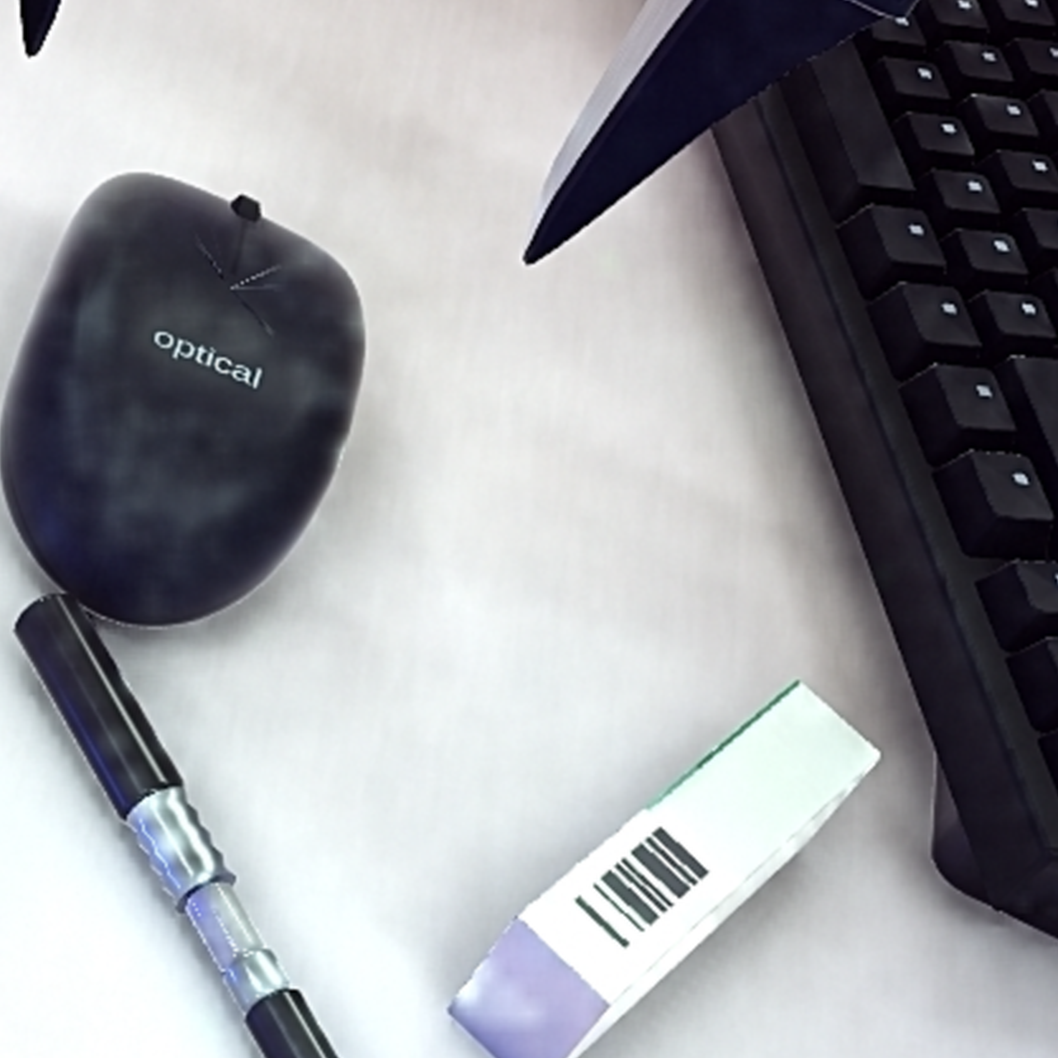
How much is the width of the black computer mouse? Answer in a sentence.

The span of the black computer mouse from edge to edge is 58 millimetres.

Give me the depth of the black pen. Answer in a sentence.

From where the picture was taken, the black pen is about 410 millimetres away.

